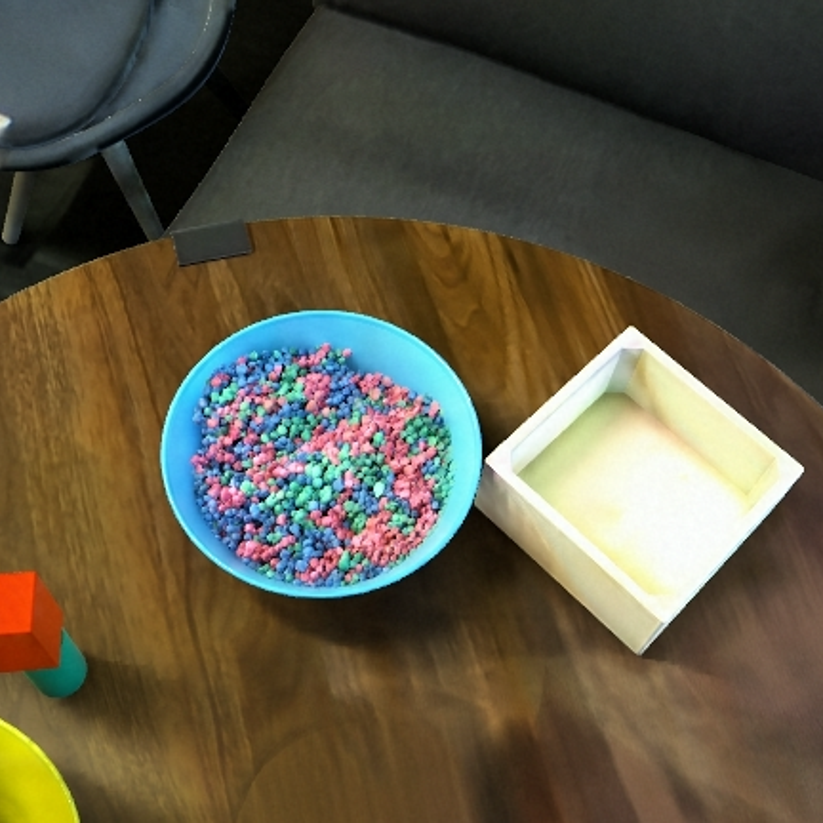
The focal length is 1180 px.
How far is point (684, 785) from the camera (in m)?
0.644
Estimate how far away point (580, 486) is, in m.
0.714
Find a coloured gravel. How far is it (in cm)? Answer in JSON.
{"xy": [315, 473], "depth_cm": 66.3}
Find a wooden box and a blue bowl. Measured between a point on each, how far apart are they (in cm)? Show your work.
Wooden box: pixel (612, 461), depth ≈ 72.4 cm
Blue bowl: pixel (311, 330), depth ≈ 69.2 cm
Gap across the image ≈ 19.6 cm
Depth gap = 72.4 - 69.2 = 3.2 cm
Total distance = sqrt(gap across the image^2 + depth gap^2) = sqrt(19.6^2 + 3.2^2) = 19.9 cm
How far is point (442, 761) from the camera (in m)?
0.638
